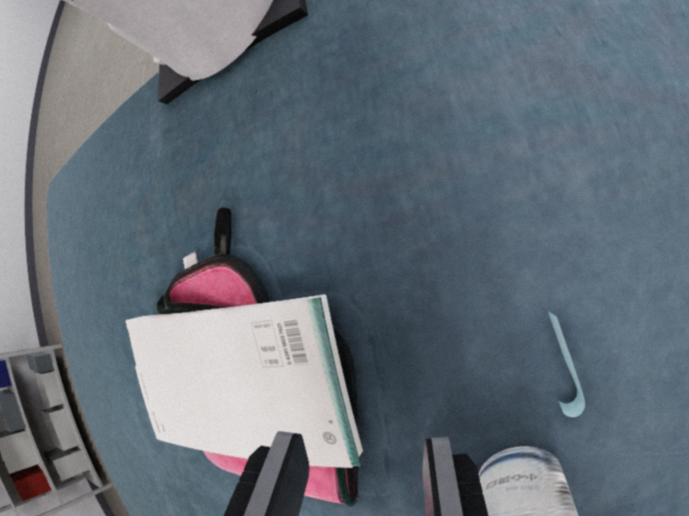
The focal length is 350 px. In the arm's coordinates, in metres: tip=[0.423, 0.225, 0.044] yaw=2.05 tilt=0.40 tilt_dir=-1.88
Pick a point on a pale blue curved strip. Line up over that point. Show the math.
Pale blue curved strip: pixel (579, 407)
Going straight down, the gripper lands at: (438, 350)
Error right in the image ≈ 0.086 m
Error up in the image ≈ -0.029 m
Image right, in the arm's axes = (cos(yaw), sin(yaw)) = (cos(2.05), sin(2.05)) = (-0.461, 0.887)
Image up, in the arm's axes = (-sin(yaw), cos(yaw)) = (-0.887, -0.461)
Move = error right × image right + error up × image up = 0.086 × (-0.461, 0.887) + (-0.029) × (-0.887, -0.461) = (-0.014, 0.090) m
Goal = tip + move = (0.423, 0.225) + (-0.014, 0.090) = (0.409, 0.315) m
Length of the move = √((-0.014)² + 0.090²) = 0.091 m
Lined up before the move (within 0.02 m)? 0.091 ≥ 0.02, so no
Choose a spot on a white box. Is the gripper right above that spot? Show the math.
White box: pixel (248, 358)
Going straight down, the gripper lands at: (438, 350)
Error right in the image ≈ -0.113 m
Error up in the image ≈ -0.010 m
Image right, in the arm's axes = (cos(yaw), sin(yaw)) = (cos(2.05), sin(2.05)) = (-0.461, 0.887)
Image up, in the arm's axes = (-sin(yaw), cos(yaw)) = (-0.887, -0.461)
Move = error right × image right + error up × image up = -0.113 × (-0.461, 0.887) + (-0.010) × (-0.887, -0.461) = (0.061, -0.096) m
Goal = tip + move = (0.423, 0.225) + (0.061, -0.096) = (0.484, 0.129) m
Length of the move = √(0.061² + (-0.096)²) = 0.114 m
Lined up (within 0.02 m)? 0.114 ≥ 0.02, so no
